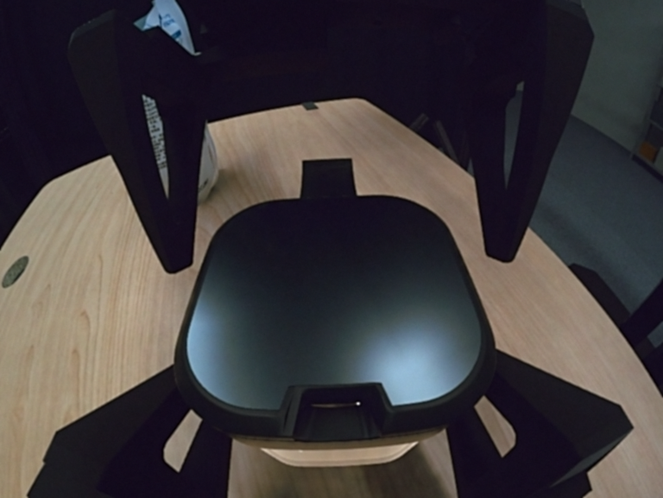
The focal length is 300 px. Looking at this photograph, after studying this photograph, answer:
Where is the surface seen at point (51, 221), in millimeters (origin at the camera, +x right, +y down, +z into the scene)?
(-358, -35, 257)

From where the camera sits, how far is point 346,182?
0.10 m

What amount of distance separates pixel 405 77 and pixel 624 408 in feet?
5.45

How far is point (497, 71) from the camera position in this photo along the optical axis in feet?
0.23

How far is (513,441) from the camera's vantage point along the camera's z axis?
0.10 metres

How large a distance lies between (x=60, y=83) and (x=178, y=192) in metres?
1.57

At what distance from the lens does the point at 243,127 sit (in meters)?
0.39

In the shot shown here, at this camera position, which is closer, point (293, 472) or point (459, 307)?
point (459, 307)

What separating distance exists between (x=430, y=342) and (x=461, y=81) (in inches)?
4.06

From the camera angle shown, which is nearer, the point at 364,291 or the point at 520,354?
the point at 364,291

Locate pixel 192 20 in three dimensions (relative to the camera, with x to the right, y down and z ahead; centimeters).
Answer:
(-59.3, -97.1, 89.6)

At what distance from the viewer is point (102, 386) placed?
0.412 ft

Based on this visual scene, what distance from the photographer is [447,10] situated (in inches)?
3.25

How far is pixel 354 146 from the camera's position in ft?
1.05

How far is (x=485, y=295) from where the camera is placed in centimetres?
16.8

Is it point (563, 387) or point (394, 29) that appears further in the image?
point (394, 29)

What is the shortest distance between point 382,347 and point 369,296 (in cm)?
1.3
